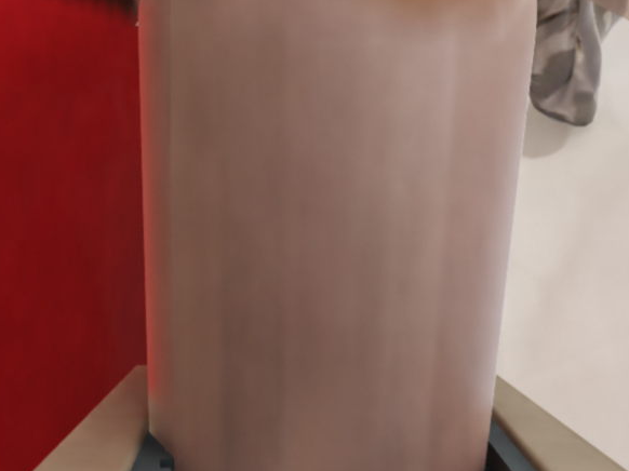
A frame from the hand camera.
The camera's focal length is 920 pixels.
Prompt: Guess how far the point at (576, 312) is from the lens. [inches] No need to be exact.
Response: 20 in

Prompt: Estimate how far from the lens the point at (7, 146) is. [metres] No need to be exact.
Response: 0.15 m

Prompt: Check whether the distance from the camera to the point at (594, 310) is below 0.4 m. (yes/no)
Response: no

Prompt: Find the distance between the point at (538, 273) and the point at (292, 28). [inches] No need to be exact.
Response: 20 in

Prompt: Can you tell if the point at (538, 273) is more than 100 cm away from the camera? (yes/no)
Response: no

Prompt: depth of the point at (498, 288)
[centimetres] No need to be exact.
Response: 7 cm

